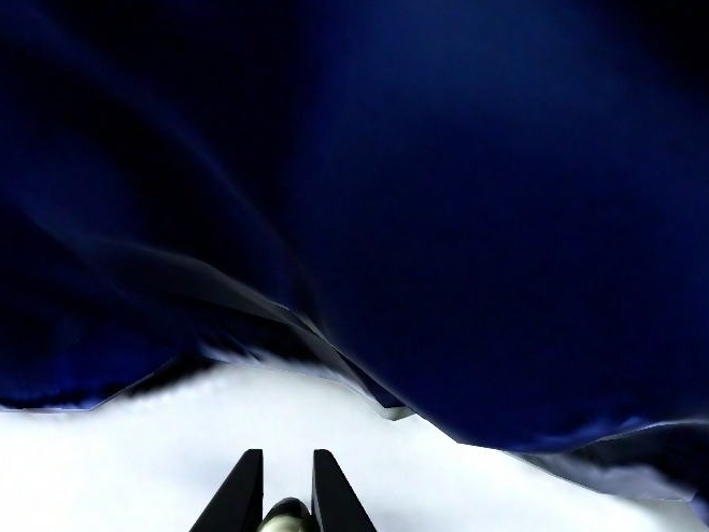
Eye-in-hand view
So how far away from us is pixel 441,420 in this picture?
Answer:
About 14.1 cm from the camera.
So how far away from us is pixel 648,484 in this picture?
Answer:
About 20.1 cm from the camera.
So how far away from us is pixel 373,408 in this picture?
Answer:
About 21.6 cm from the camera.
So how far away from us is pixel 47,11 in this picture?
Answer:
About 11.4 cm from the camera.
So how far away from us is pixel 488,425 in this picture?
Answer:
About 13.7 cm from the camera.
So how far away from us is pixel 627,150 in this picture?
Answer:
About 11.9 cm from the camera.
